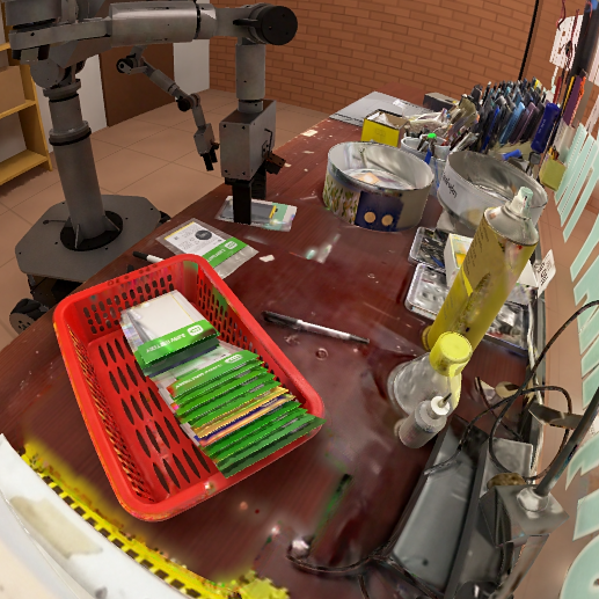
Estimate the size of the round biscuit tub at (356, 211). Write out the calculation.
True size ~ 19.2 cm
Edges: (325, 173), (427, 199)
Apparent size = sqrt((427 - 325)**2 + (199 - 173)**2) = 105 px
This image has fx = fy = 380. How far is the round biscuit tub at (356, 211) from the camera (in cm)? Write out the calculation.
Distance from the camera = focal length * true size / apparent size = 380 * 19.2 / 105 = 69.5 cm
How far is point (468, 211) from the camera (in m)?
0.558
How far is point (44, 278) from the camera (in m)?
1.338
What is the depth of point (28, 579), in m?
0.126
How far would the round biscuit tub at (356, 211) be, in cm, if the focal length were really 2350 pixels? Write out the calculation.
Distance from the camera = focal length * true size / apparent size = 2350 * 19.2 / 105 = 429.7 cm
